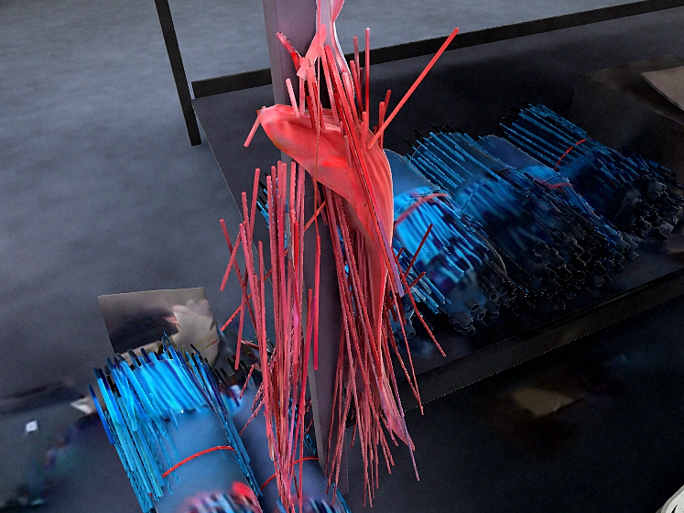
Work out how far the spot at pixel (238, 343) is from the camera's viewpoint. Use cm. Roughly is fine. 39 cm
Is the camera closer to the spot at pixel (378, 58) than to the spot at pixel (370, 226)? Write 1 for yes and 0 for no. 0
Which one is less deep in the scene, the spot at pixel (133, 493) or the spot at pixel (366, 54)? the spot at pixel (366, 54)
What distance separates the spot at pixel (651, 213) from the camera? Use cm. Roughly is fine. 80 cm
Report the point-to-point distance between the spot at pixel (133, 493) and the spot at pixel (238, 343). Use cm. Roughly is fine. 43 cm
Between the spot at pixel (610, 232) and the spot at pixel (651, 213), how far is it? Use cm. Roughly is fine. 13 cm
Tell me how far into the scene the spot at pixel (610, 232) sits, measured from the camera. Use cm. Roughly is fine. 73 cm
